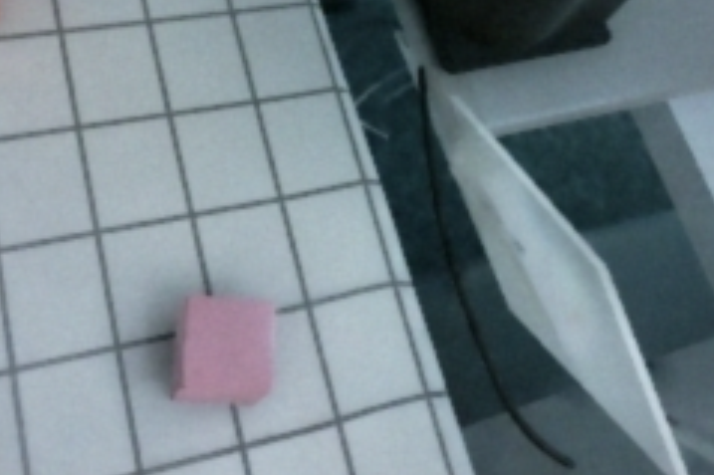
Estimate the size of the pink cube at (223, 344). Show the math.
Actual span ≈ 4.0 cm
Edge pixels: (221, 403), (226, 296)
Span in the image = √((226 − 221)² + (403 − 296)²) = 107 px
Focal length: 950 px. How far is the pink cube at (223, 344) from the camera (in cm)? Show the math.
Depth = focal length × actual span ÷ span in the image = 950 × 4.0 ÷ 107 = 35.5 cm
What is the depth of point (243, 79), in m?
0.439
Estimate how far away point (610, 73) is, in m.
0.474
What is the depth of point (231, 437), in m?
0.370
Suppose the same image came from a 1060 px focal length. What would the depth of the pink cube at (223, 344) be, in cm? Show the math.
Depth = focal length × actual span ÷ span in the image = 1060 × 4.0 ÷ 107 = 39.6 cm
